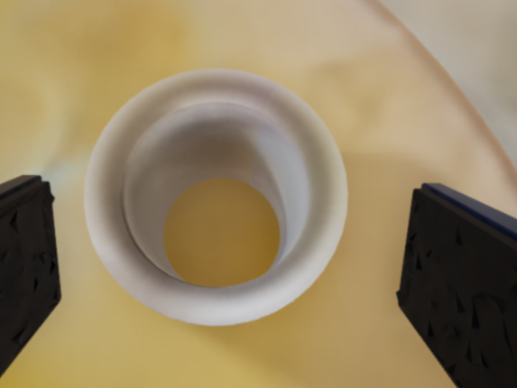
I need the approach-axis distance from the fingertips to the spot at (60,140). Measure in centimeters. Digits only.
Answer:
3.9
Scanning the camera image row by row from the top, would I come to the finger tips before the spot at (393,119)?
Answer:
no
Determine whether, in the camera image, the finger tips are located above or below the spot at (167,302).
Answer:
above
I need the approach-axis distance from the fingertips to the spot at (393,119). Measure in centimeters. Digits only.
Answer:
4.3
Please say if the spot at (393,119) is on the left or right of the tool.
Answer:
right
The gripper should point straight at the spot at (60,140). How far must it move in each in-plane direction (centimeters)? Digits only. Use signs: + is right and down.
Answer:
[-4.7, -1.6]
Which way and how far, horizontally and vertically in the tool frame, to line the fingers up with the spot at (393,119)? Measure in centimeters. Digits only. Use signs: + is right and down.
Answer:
[4.5, -2.1]
